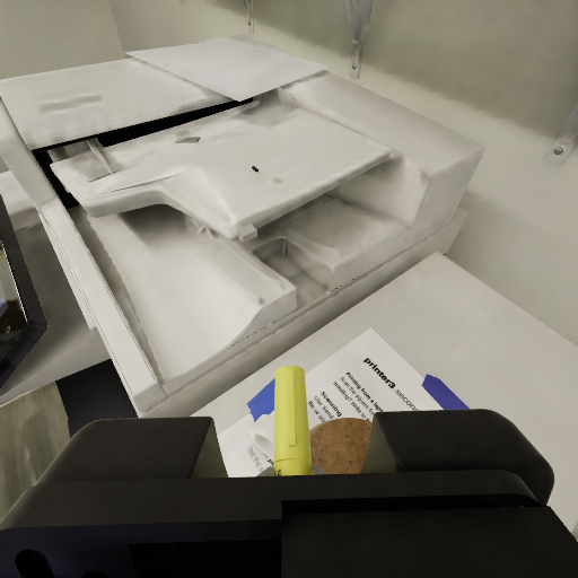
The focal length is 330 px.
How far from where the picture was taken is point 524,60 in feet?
1.499

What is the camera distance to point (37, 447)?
120.4 cm

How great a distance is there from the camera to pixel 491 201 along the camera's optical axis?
577 millimetres

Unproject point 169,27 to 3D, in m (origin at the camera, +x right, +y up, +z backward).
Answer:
(-0.443, 0.971, -1.226)

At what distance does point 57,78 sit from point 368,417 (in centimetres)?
62.0

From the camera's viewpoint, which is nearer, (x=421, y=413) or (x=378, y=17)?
(x=421, y=413)

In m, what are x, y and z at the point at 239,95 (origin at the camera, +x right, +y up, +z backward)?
(-0.068, 0.269, -0.459)

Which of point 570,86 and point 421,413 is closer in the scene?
point 421,413

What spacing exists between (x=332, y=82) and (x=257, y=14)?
0.511m

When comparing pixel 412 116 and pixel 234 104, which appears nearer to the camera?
pixel 412 116

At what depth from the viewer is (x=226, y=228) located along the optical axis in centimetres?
29.5

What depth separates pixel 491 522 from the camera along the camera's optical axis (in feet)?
0.112

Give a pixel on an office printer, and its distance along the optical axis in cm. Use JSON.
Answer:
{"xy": [128, 198], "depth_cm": 36.5}

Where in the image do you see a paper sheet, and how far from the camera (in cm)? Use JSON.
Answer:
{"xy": [230, 68], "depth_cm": 52.8}

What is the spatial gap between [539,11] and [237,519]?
63.5 centimetres

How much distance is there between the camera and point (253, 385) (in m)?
0.344

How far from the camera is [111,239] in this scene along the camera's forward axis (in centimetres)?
43.6

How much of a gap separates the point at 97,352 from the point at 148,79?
1.311ft

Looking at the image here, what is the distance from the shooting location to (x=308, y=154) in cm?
38.2
